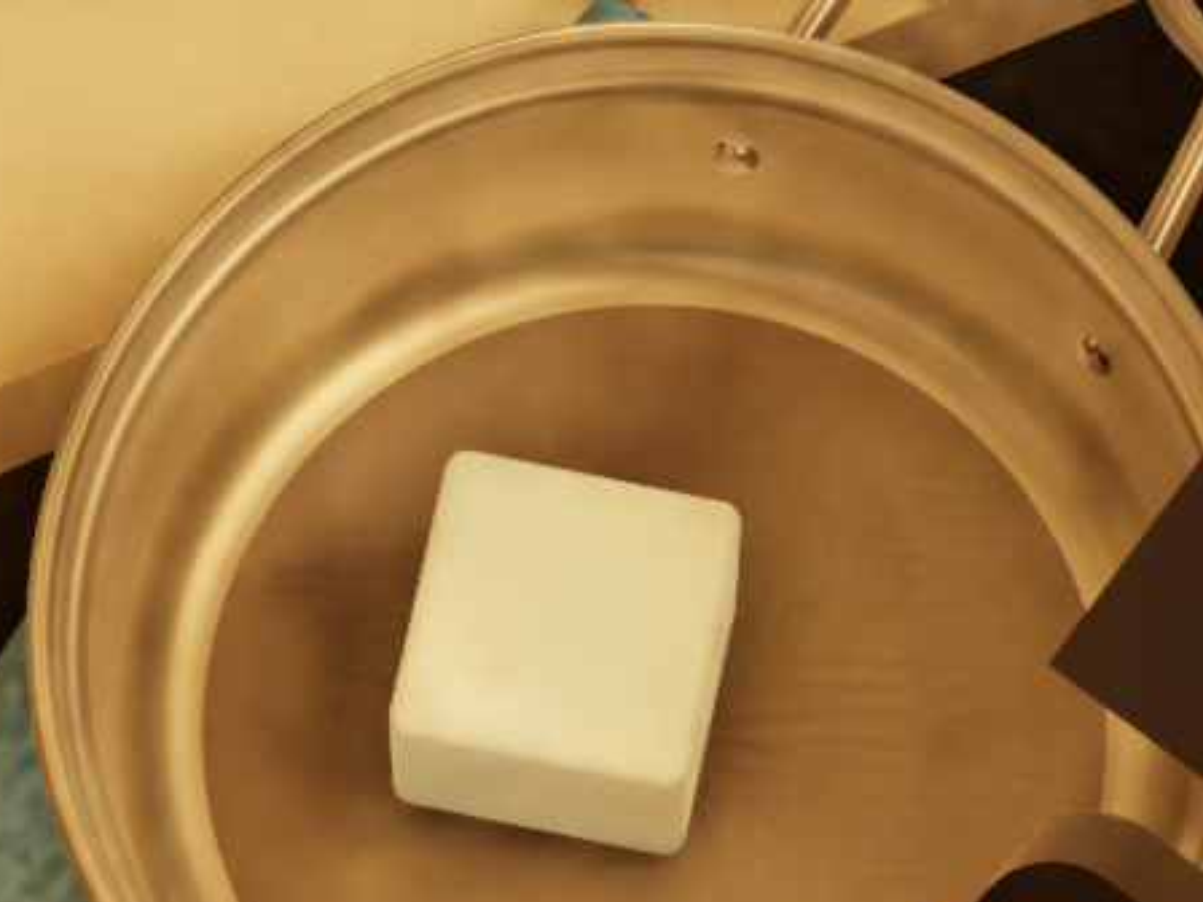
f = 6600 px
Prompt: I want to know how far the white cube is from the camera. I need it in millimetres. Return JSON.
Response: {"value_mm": 524}

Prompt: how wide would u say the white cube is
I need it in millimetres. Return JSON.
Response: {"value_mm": 26}

